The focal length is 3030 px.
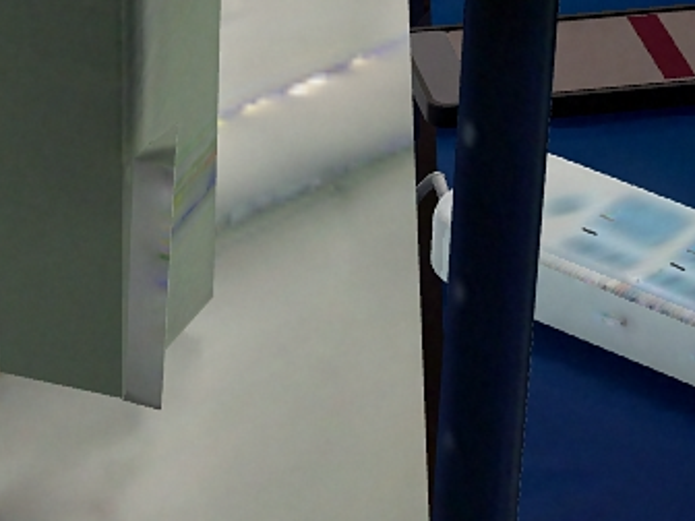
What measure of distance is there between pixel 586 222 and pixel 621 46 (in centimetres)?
19.3

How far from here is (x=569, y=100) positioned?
139.1cm

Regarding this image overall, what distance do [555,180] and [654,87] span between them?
13.0 centimetres

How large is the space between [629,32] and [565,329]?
0.246 metres

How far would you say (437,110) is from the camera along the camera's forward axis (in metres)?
1.380

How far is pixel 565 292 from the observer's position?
1.235 meters

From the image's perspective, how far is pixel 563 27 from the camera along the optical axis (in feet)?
4.742

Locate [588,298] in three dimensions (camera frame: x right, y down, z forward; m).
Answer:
(0.098, 0.016, 1.229)

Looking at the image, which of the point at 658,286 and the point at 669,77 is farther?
the point at 669,77

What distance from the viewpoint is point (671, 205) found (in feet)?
4.177

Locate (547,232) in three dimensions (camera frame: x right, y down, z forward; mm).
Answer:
(83, -12, 1253)

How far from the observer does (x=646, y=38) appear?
1.438 meters

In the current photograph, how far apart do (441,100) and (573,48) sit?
82 mm

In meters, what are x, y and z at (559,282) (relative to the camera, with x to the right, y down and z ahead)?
(0.086, 0.009, 1.235)

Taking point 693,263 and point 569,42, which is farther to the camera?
point 569,42

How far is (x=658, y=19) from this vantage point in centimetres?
145.4

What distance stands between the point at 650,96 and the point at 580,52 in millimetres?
46

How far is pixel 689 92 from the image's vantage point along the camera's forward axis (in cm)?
140.3

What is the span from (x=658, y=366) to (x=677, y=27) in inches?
10.85

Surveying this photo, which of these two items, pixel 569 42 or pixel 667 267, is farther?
pixel 569 42

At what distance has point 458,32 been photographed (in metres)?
1.439
